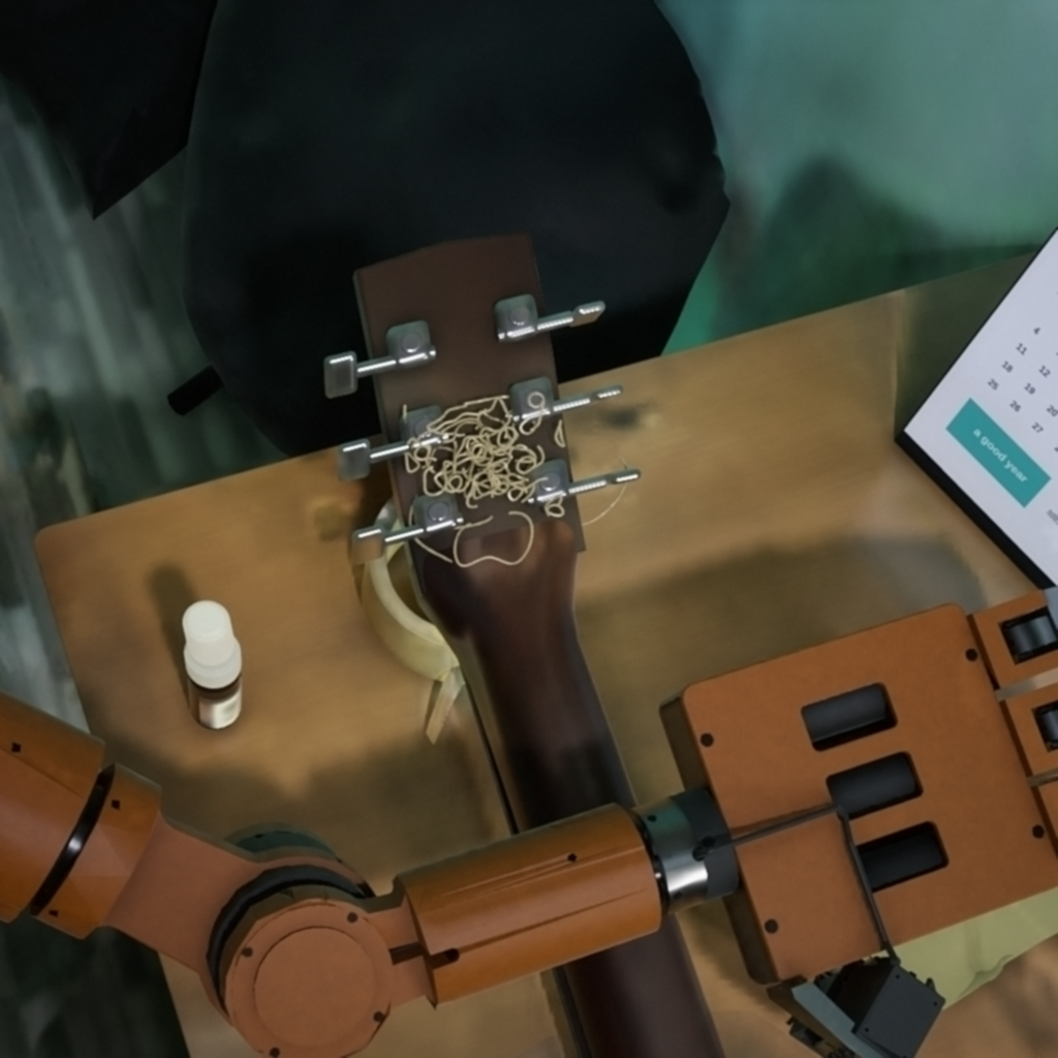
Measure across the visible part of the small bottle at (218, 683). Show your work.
True size ≈ 2.4 cm
Opposite edges: (189, 687), (241, 681)
Size in the image = √((241 − 189)² + (687 − 681)²) = 52 px
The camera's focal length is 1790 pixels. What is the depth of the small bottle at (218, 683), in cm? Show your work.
Distance from the camera = focal length × true size ÷ size in the image = 1790 × 2.4 ÷ 52 = 82.6 cm
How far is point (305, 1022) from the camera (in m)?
0.63
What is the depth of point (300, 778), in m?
0.84
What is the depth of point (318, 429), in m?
1.25
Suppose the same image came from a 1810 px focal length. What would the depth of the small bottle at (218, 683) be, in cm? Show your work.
Distance from the camera = focal length × true size ÷ size in the image = 1810 × 2.4 ÷ 52 = 83.5 cm
